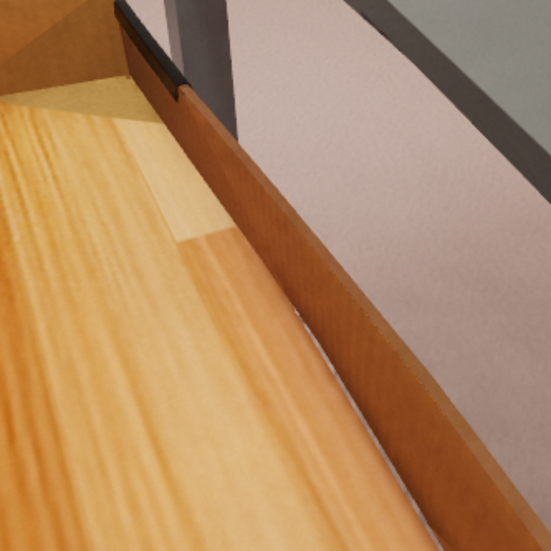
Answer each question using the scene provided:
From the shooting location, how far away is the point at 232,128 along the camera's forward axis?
71.4 cm

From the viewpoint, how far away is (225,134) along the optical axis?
17.3 centimetres

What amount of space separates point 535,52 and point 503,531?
152mm

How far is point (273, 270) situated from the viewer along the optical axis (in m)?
0.172

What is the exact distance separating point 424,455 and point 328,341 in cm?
3.4

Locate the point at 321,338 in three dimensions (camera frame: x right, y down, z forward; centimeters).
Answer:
(0.9, 1.2, 15.6)

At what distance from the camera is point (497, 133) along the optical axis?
204mm

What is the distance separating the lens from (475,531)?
0.115m

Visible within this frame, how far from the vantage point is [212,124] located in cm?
17.6

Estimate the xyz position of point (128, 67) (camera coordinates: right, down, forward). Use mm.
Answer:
(-41, -59, 238)

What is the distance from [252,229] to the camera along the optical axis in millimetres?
176

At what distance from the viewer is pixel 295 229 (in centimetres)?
14.9

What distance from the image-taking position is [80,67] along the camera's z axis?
0.771ft

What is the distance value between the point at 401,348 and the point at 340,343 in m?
0.022

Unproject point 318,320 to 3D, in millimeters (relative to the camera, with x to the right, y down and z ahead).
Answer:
(8, 8, 154)
